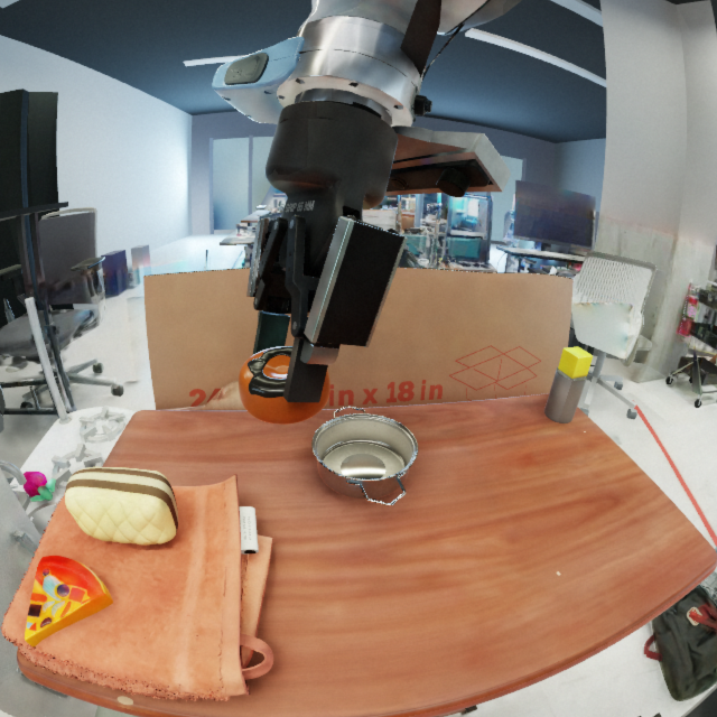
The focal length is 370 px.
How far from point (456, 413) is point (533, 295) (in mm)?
207

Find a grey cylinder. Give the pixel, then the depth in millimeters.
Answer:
(559, 398), 414 millimeters

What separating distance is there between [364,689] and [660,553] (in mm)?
280

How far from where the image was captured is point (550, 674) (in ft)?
0.517

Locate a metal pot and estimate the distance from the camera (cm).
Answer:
[372, 452], 37.1 cm

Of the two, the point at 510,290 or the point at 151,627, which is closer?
the point at 151,627

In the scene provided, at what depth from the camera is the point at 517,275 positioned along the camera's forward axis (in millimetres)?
467

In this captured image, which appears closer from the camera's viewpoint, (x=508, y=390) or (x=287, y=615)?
(x=287, y=615)

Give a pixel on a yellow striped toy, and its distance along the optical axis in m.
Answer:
(138, 515), 0.196 m

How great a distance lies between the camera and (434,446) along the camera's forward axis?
0.385m

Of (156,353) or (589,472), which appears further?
(156,353)

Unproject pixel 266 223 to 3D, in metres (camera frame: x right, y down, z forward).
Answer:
(-0.067, -0.098, 0.249)

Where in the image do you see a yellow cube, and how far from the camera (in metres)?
(576, 356), 0.388 metres

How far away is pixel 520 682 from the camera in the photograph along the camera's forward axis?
15.4 centimetres

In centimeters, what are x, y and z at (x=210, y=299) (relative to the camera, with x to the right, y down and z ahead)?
(-17.6, -6.9, 40.6)

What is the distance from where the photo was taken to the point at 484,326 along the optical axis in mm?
477

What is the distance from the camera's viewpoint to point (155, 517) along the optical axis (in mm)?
201

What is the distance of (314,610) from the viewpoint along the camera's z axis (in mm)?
211

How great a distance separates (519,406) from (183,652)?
45.8 cm

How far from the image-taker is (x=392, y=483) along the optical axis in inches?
12.11

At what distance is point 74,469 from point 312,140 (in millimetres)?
850
